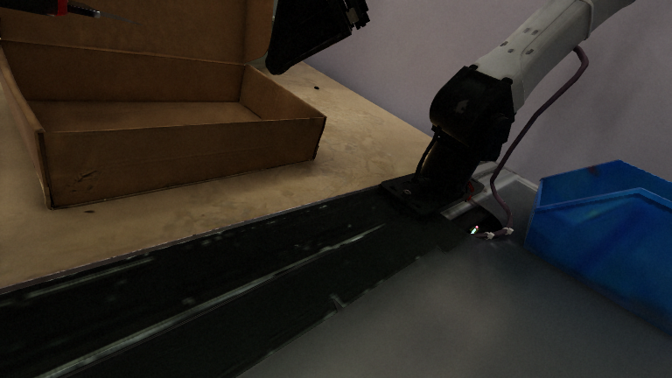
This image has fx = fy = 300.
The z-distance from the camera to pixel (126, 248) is 21.2 cm.
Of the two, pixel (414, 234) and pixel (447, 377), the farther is pixel (414, 234).
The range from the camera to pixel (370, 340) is 20.6 cm.
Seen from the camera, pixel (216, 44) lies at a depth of 41.8 cm.
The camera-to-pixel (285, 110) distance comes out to 42.0 cm.
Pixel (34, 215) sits 21.1 cm from the camera.
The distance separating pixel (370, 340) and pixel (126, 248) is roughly 18.1 cm.
